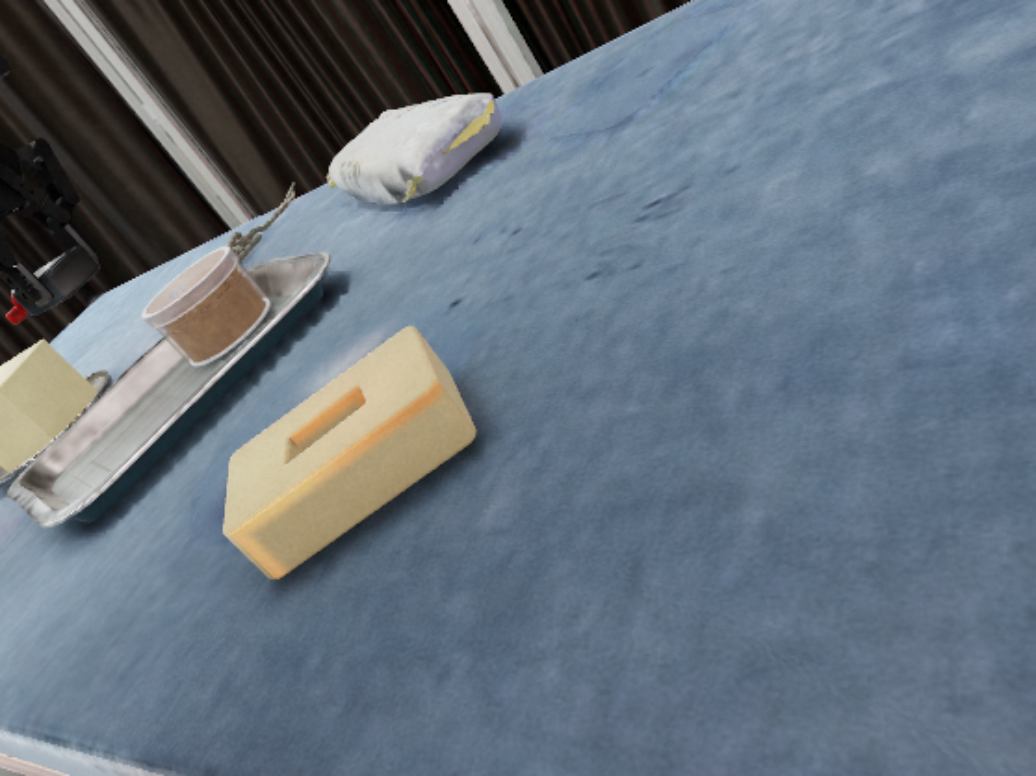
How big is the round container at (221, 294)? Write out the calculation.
Actual size ≈ 7.6 cm
Edges: (169, 341), (249, 274)
Apparent size = √((249 − 169)² + (341 − 274)²) = 104 px
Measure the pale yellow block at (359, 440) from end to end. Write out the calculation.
Actual size ≈ 10.7 cm
Edges: (226, 536), (451, 376)
Apparent size = √((451 − 226)² + (536 − 376)²) = 276 px
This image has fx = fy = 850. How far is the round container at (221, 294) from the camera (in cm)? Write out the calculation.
Distance from the camera = focal length × actual size / apparent size = 850 × 7.6 / 104 = 62.1 cm
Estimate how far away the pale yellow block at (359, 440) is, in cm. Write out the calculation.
Distance from the camera = focal length × actual size / apparent size = 850 × 10.7 / 276 = 33.0 cm
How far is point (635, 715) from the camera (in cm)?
19.8
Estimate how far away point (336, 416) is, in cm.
36.3
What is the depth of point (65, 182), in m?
0.716
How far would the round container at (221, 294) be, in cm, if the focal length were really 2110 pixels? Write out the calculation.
Distance from the camera = focal length × actual size / apparent size = 2110 × 7.6 / 104 = 154.2 cm
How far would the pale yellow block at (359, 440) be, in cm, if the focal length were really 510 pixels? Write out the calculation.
Distance from the camera = focal length × actual size / apparent size = 510 × 10.7 / 276 = 19.8 cm
